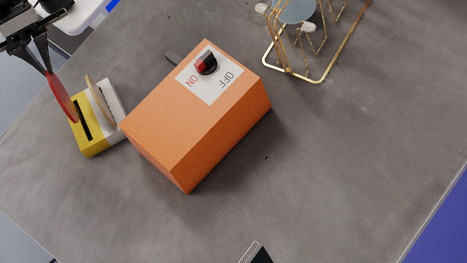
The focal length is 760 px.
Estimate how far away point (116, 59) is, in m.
1.555
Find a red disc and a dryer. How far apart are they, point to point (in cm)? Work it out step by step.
Red disc: pixel (74, 118), depth ≈ 137.7 cm
Dryer: pixel (191, 148), depth ≈ 127.6 cm
Difference across the image ≈ 21.3 cm
Depth difference = 137.7 - 127.6 = 10.1 cm
Total distance = √(difference across the image² + depth difference²) = √(21.3² + 10.1²) = 23.6 cm
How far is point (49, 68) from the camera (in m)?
1.374
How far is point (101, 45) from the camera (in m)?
1.586
